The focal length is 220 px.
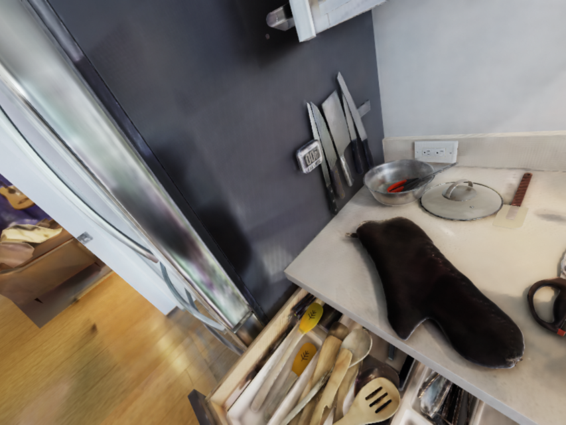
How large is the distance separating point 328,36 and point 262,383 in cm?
92.4

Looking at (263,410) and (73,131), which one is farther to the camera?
(263,410)

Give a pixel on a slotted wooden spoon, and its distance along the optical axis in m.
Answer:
(358, 410), 0.447 m

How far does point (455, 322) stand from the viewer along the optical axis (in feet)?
1.30

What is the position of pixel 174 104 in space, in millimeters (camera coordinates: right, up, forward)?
(-193, 191, 383)

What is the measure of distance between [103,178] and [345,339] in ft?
1.97

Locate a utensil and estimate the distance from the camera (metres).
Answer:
(503, 220), 0.562 metres

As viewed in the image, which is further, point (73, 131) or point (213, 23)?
point (213, 23)

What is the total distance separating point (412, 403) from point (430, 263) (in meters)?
0.29

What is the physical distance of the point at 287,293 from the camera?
0.71 m

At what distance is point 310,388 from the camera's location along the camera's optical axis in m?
0.52

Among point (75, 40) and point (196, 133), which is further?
point (196, 133)

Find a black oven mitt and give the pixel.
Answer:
[418,262]

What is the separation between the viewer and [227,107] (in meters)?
0.45

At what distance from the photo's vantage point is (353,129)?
0.73 m

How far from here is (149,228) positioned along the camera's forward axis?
405 millimetres

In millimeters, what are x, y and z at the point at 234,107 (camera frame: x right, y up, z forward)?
(-103, 219, 458)

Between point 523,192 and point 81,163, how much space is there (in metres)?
0.96

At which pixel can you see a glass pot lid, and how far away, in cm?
(456,204), 62.0 cm

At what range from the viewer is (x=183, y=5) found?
0.36 meters

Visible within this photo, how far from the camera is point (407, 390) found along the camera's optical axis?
0.46m
